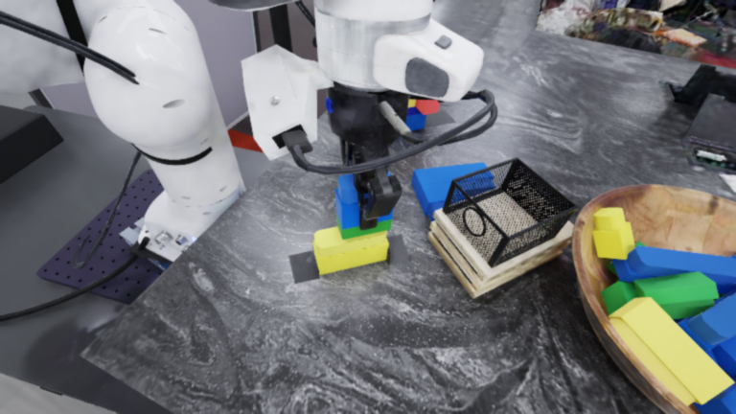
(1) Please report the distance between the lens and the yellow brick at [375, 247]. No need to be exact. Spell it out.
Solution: Seventeen inches
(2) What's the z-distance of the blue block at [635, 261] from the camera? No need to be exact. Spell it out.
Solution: Fifteen inches
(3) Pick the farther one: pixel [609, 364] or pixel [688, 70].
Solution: Pixel [688, 70]
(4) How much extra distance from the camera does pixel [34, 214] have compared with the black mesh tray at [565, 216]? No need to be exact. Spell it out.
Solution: Thirteen inches
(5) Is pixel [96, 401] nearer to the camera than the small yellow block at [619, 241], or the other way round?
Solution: The small yellow block at [619, 241]
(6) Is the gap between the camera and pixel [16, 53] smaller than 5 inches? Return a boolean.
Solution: False
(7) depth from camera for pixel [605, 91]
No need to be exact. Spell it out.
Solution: Thirty-two inches
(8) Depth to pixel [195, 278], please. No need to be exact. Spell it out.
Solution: Seventeen inches
